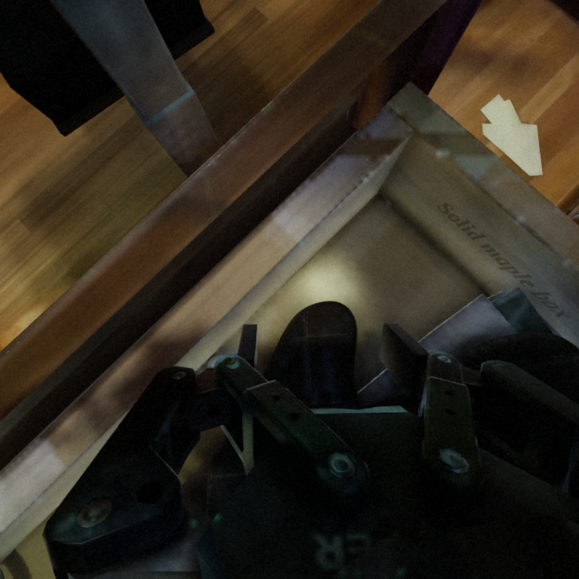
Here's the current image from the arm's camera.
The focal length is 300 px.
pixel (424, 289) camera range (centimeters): 19.9
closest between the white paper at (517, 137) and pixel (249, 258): pixel (249, 258)
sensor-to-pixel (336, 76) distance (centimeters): 10.4
